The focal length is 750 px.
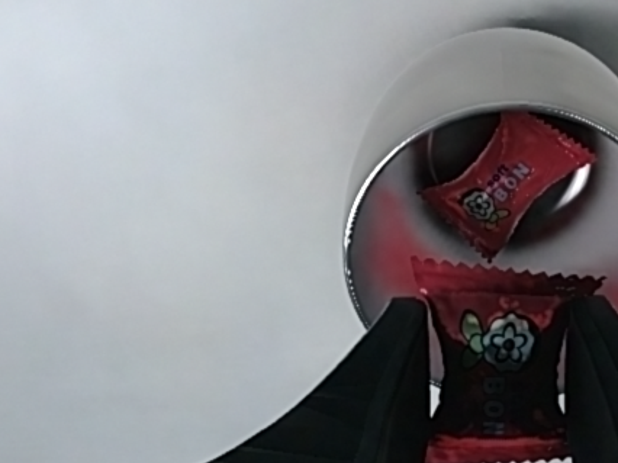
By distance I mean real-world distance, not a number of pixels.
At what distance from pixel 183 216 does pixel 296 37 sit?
6.9cm

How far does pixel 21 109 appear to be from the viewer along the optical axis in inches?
9.15

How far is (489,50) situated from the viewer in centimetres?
14.8

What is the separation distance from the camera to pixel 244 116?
215mm

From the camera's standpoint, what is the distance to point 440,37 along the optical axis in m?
0.192

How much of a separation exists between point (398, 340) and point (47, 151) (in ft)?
0.556

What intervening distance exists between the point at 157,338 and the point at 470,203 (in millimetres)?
128

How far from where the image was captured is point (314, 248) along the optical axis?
0.229 meters

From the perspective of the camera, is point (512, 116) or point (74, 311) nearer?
point (512, 116)

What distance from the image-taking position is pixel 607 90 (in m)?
0.137

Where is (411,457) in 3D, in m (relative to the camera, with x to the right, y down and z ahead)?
(0.014, 0.034, 0.106)

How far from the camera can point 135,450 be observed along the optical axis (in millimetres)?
287

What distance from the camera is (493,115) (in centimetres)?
19.2

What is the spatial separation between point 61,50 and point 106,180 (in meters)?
0.043

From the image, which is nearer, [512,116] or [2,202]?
[512,116]

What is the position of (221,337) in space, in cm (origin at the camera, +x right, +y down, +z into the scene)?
(-3.0, 3.6, 25.2)
